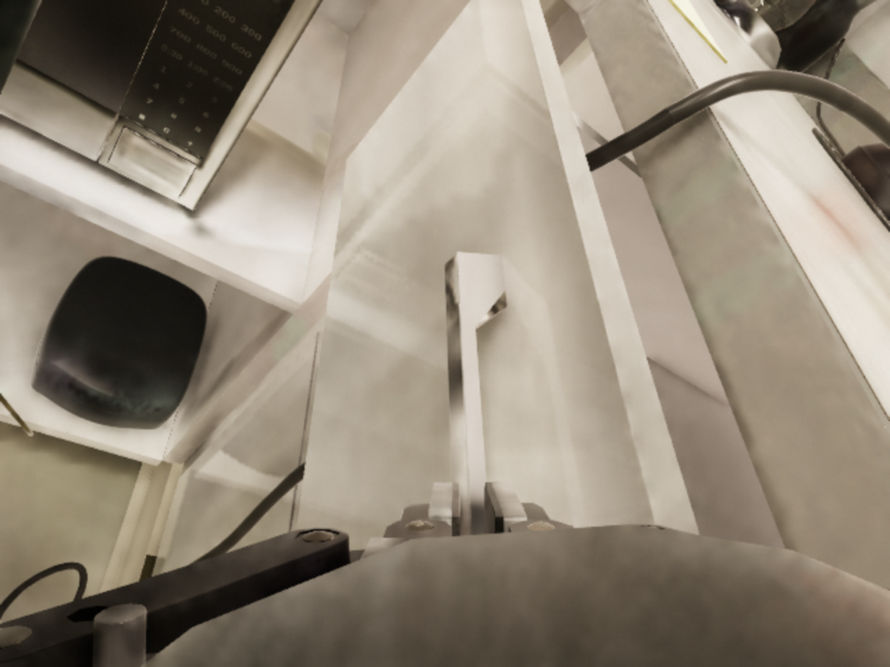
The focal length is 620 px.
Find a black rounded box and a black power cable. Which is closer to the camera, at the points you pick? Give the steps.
Black rounded box: pixel (116, 305), depth ≈ 86.3 cm
Black power cable: pixel (867, 116), depth ≈ 28.6 cm
Compare the depths: 28.6 < 86.3
Closer to the camera: black power cable
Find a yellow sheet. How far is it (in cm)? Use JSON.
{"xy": [722, 57], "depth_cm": 44.4}
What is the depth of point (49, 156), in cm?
53.6
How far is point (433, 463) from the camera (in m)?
0.219
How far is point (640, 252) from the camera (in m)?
0.450
